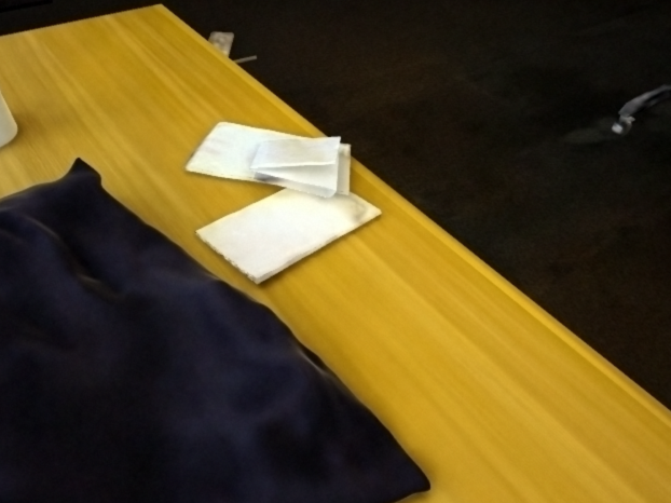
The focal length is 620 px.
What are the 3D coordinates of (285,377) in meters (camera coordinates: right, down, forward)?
(-0.043, 0.107, 0.527)

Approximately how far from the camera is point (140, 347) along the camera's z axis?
1.784 feet

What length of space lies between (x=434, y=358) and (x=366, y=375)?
2.84 inches

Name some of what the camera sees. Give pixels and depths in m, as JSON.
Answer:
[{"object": "white folded paper", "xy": [232, 154], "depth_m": 0.820}]

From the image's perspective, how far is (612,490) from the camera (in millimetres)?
526

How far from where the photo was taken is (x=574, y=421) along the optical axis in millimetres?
573

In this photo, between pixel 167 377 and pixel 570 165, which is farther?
pixel 570 165

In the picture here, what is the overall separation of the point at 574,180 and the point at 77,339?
192.7 centimetres

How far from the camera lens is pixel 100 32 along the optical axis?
1070 millimetres

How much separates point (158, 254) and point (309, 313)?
16.5cm

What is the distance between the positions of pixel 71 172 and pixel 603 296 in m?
1.49

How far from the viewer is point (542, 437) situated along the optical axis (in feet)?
1.83

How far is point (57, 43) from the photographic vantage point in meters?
1.03

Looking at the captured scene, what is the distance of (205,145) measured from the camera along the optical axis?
2.736 feet

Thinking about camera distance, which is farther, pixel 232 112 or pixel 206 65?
pixel 206 65

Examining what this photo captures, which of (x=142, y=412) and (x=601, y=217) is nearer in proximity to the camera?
(x=142, y=412)

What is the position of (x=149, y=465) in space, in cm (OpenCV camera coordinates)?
(-14.3, 16.4, 47.5)

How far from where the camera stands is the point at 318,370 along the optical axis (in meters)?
0.55
